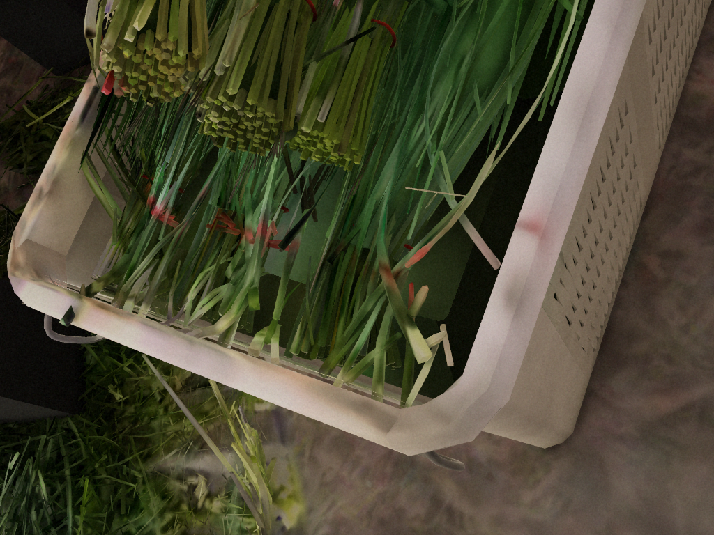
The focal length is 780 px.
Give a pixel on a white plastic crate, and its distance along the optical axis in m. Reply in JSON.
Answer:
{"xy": [526, 326], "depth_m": 0.462}

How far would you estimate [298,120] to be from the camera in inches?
20.07

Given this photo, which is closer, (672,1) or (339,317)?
(339,317)

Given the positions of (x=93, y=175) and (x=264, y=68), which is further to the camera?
(x=93, y=175)

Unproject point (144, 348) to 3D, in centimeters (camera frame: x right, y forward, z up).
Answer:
(-15.5, 57.0, -5.9)

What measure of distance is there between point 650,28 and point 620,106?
0.077 metres

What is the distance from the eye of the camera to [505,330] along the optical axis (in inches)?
17.75

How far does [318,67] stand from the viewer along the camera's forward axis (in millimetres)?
543

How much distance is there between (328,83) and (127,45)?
134mm

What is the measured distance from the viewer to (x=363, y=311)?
21.12 inches

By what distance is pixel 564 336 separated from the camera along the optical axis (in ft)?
2.018

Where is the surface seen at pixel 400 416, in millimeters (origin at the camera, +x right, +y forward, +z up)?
(26, 461, -88)

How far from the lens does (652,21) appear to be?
0.614 m

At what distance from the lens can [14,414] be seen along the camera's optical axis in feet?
3.232

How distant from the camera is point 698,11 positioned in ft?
2.578

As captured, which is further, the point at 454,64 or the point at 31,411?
the point at 31,411

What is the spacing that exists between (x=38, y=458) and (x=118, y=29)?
0.688 metres

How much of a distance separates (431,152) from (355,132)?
0.054 metres
